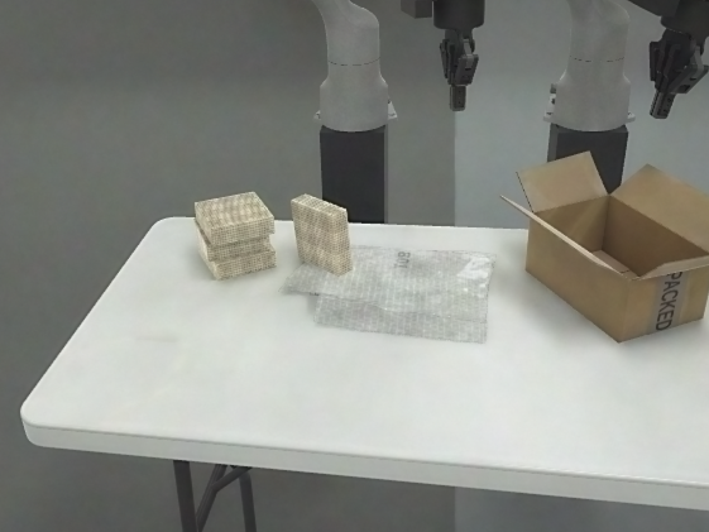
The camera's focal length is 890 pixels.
Which is nearer to the camera, would you say: the beige plaid box at 244,219 or the spot at pixel 618,173? Format: JSON
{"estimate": "beige plaid box at 244,219"}
Is the spot at pixel 661,241 at a shallower depth than the spot at pixel 617,425? Format: JSON
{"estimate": false}
So how far away from us is the clear bubble wrap at 445,286 in this picture? Use feet. Format: JSON
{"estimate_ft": 4.4}
Measure how far the clear bubble wrap at 445,286 and the spot at pixel 518,475 are from each other. Use feet. Format: JSON
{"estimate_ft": 1.3}
What depth would a depth sensor at the camera report for the brown cardboard box at 608,272? Use feet. Format: JSON
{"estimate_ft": 3.9}
Need depth of the spot at pixel 29,413 from the camera. Use feet. Format: JSON
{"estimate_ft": 3.6}
Does the camera see the spot at pixel 557,139 from a shorter distance than the spot at pixel 235,340? Format: JSON
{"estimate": false}
